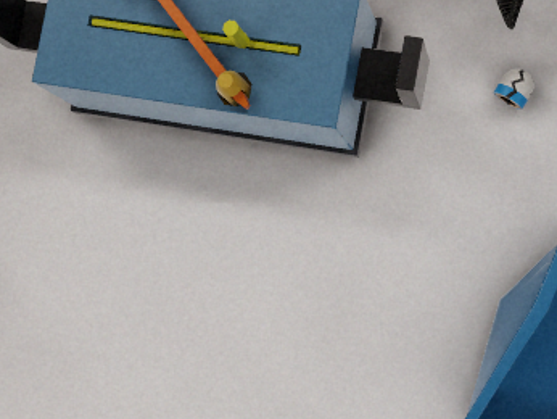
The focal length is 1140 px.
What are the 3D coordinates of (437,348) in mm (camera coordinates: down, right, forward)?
(112, 128, 913)

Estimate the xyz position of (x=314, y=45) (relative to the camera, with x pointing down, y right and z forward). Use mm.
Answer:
(-121, 27, 858)

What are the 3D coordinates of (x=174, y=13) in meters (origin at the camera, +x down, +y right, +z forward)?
(-0.147, -0.078, 0.870)

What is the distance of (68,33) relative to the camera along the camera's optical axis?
0.900m

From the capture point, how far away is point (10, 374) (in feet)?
3.232

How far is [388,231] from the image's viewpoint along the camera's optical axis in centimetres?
93.4

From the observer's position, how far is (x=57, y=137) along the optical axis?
3.293 ft

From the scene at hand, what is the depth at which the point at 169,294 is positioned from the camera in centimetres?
96.5

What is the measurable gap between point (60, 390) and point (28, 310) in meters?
0.075

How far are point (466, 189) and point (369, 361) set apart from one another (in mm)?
160

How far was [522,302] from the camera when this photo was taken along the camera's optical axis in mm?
860

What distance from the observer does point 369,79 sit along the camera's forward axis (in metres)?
0.891

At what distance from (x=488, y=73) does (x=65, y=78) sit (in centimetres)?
33.8

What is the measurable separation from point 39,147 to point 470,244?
0.382 metres

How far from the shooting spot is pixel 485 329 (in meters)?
0.907

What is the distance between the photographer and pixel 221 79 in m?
0.841
